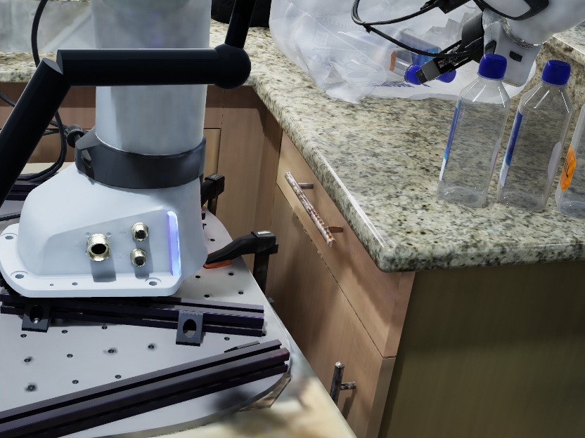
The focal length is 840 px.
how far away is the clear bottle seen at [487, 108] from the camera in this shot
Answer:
About 38.5 in
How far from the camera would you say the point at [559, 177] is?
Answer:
About 45.5 in
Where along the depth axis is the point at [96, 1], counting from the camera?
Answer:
About 28.7 in
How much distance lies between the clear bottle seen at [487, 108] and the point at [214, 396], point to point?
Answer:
About 18.1 in
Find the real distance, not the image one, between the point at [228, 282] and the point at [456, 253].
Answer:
About 10.3 in
